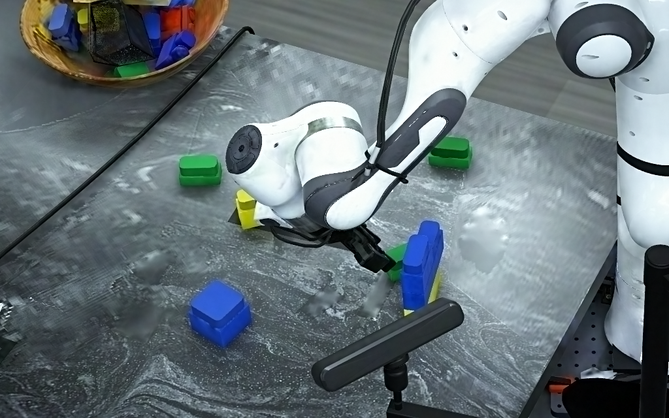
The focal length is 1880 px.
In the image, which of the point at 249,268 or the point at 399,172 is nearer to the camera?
the point at 399,172

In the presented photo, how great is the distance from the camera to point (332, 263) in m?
2.79

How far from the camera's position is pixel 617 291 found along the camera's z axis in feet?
8.97

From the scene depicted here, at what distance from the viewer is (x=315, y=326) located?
8.881ft

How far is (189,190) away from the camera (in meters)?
2.92

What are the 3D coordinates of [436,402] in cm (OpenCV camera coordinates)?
(14.0, 26.7, 259.4)

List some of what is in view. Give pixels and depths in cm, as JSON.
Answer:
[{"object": "black mesh basket", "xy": [134, 20], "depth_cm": 308.8}, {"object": "blue square block", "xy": [223, 315], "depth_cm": 266.3}, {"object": "black cord", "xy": [61, 205], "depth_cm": 289.6}, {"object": "green block", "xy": [193, 169], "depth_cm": 290.2}, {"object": "long blue block", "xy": [432, 228], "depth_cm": 269.0}]

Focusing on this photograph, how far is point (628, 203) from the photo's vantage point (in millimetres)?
2499

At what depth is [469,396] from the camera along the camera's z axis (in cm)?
259.6

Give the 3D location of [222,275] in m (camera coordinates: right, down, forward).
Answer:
(-0.166, 0.099, 2.791)

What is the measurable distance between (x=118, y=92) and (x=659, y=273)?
1.16 metres

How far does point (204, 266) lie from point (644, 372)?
72.8cm

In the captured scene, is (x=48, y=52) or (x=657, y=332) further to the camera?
(x=48, y=52)

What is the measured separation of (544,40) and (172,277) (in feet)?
6.41

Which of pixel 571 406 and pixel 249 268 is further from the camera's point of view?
pixel 249 268

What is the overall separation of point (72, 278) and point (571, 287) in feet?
2.42

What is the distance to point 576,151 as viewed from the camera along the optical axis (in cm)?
290.2

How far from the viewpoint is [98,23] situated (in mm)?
3083
